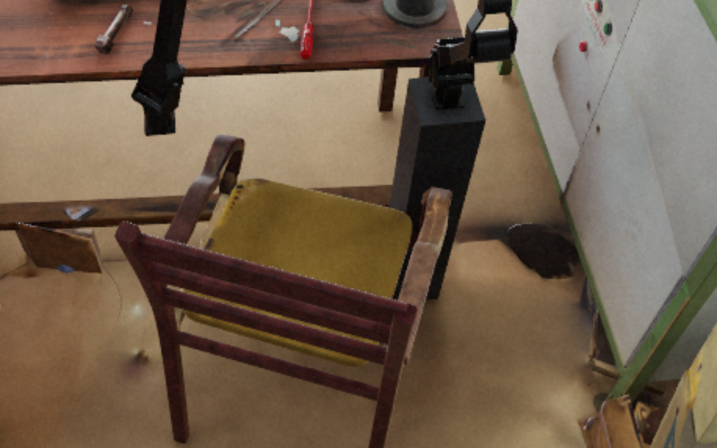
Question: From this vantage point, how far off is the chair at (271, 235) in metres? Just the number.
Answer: 2.02

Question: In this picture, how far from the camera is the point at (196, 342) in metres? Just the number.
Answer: 1.87

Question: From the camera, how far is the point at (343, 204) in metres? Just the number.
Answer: 2.07

